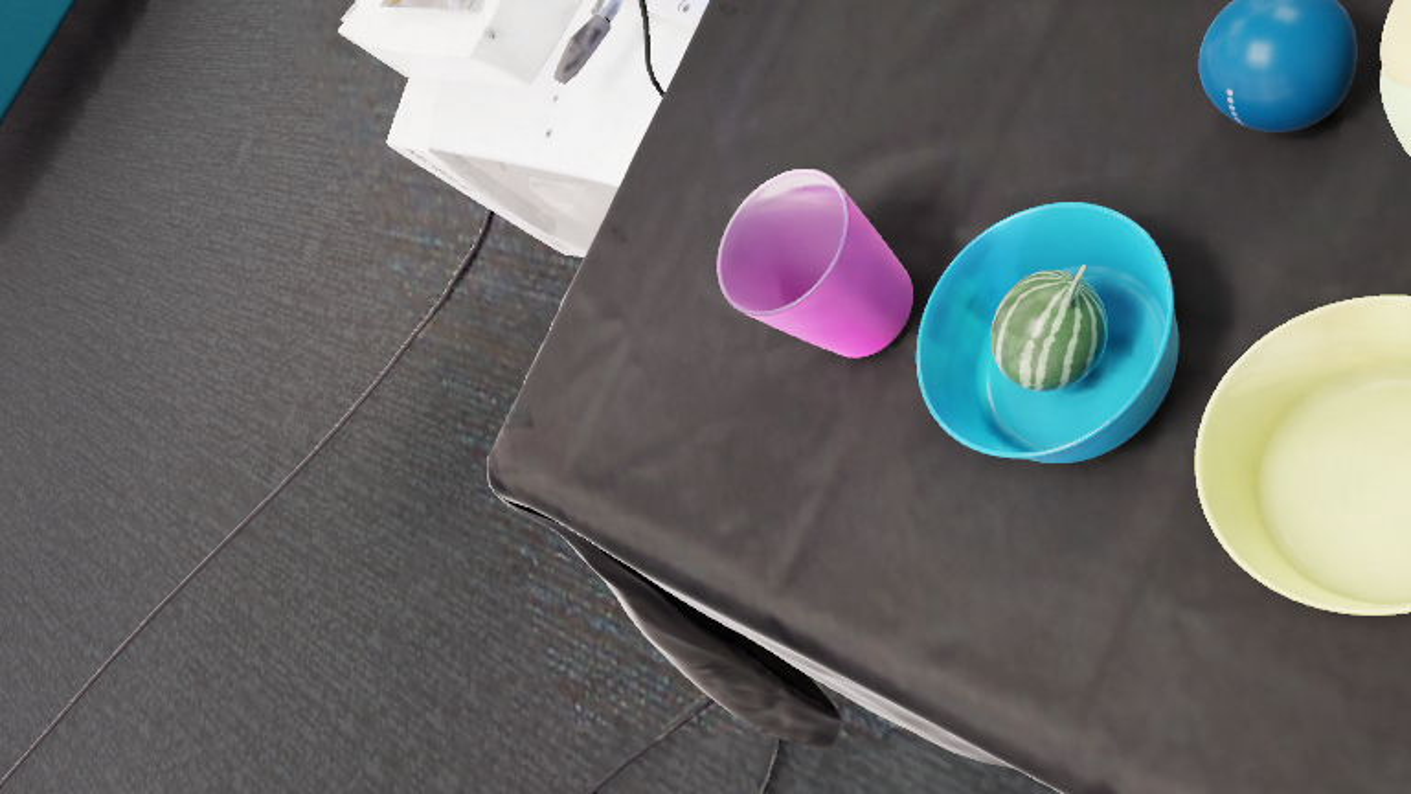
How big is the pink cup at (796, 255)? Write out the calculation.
True size ≈ 10.3 cm
Endpoints: (743, 202), (886, 345)
Size in pixels = √((886 - 743)² + (345 - 202)²) = 202 px
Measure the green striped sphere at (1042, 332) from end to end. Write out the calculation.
True size ≈ 5.0 cm
Endpoints: (992, 350), (1105, 312)
Size in pixels = √((1105 - 992)² + (350 - 312)²) = 119 px
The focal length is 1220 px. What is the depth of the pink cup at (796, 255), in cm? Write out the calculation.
Distance = focal length · true size / size in pixels = 1220 · 10.3 / 202 = 62.2 cm
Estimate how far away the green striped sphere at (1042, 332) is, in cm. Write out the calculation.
Distance = focal length · true size / size in pixels = 1220 · 5.0 / 119 = 51.3 cm
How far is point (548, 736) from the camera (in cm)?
146.0
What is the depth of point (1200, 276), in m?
0.541
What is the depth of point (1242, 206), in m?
0.540
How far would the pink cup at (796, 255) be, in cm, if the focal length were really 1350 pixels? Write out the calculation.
Distance = focal length · true size / size in pixels = 1350 · 10.3 / 202 = 68.8 cm
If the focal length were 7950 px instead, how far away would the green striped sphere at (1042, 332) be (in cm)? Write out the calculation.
Distance = focal length · true size / size in pixels = 7950 · 5.0 / 119 = 334.0 cm
